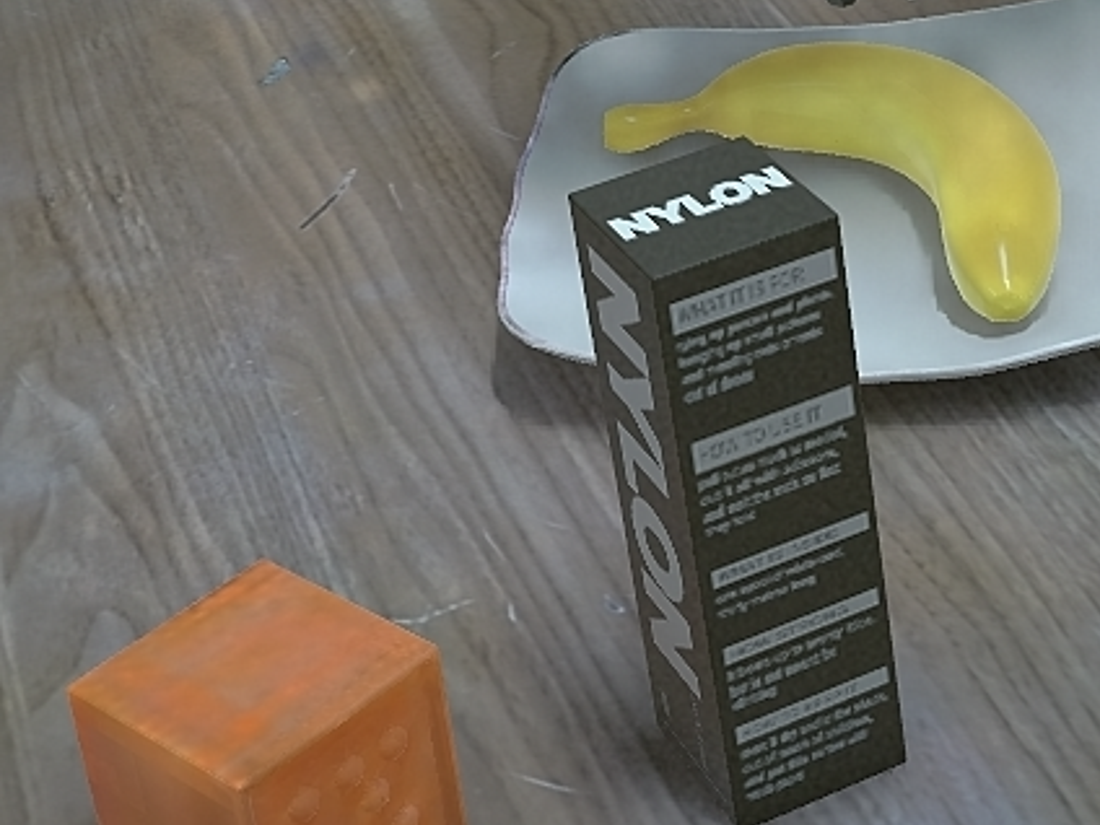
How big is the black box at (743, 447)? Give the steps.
Real size ≈ 13.9 cm
Endpoints: (694, 150), (803, 806)
Apparent size = √((803 - 694)² + (806 - 150)²) = 665 px
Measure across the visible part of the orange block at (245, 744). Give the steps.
Real size ≈ 7.4 cm
Endpoints: (85, 771), (448, 712)
Apparent size = √((448 - 85)² + (771 - 712)²) = 368 px
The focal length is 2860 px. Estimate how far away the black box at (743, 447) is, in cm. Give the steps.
Distance from the camera = focal length × real size / apparent size = 2860 × 13.9 / 665 = 59.8 cm
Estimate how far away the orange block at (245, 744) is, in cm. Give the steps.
Distance from the camera = focal length × real size / apparent size = 2860 × 7.4 / 368 = 57.5 cm
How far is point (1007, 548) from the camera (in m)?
0.67
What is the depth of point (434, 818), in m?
0.59
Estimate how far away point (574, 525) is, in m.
0.70
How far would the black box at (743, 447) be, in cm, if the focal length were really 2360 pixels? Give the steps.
Distance from the camera = focal length × real size / apparent size = 2360 × 13.9 / 665 = 49.3 cm
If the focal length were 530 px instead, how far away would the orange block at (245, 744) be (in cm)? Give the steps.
Distance from the camera = focal length × real size / apparent size = 530 × 7.4 / 368 = 10.7 cm
